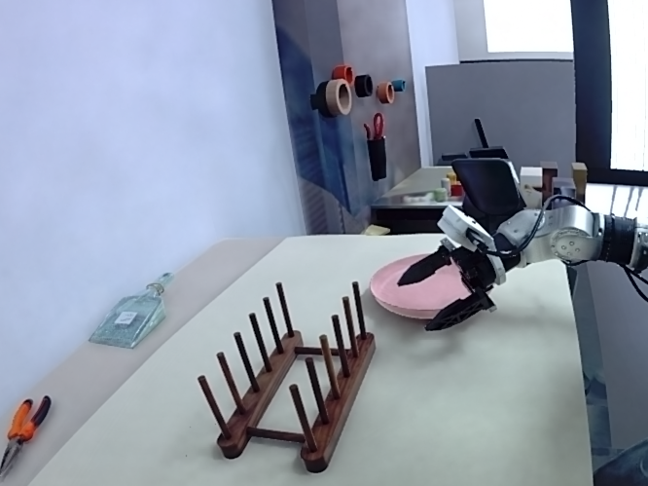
Question: Depth reading at the wooden dish rack near (356,355)? Say it as you would aloud.
Answer: Twenty inches

Question: distance from camera to point (208,233)? Say it as you would aloud.
Answer: Forty-three inches

Question: Is point (350,247) nearer the camera than point (508,428), or is it the reverse?
Answer: Point (508,428)

Question: Find the real distance, not the image one, between the wooden dish rack near (356,355) and point (508,428). Say it as you would aloud.
Answer: Eight inches

Question: Which one's further back, point (166,196) or point (313,204)?
Answer: Point (313,204)

Question: Tell me the distance between the camera and point (381,35). Say it as you would aloud.
Answer: Seventy-six inches

Question: Tell me the distance from the viewpoint to point (418,173). Say it as you would aloud.
Answer: Ninety-one inches

